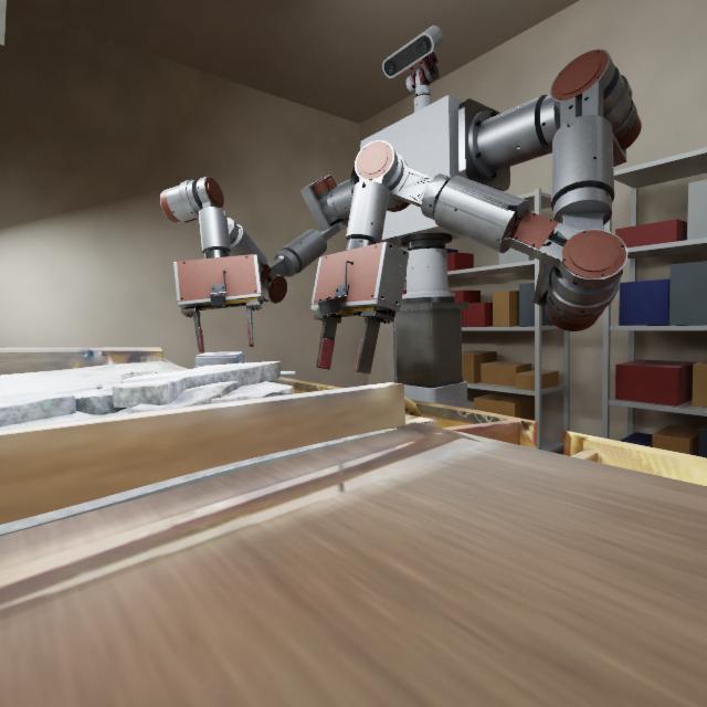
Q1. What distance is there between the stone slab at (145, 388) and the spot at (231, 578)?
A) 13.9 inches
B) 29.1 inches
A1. A

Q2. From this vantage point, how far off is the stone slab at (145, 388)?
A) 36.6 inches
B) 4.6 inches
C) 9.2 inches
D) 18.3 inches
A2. D

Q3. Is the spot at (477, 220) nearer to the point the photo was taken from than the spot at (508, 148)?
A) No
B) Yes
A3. B

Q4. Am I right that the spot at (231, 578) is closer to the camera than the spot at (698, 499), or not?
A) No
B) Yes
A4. B

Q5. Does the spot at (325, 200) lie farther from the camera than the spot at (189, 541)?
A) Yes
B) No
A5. A

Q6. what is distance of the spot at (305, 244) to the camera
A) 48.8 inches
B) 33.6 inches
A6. A

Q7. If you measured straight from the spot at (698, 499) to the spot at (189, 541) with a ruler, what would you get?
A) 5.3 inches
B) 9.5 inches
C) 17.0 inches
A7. B

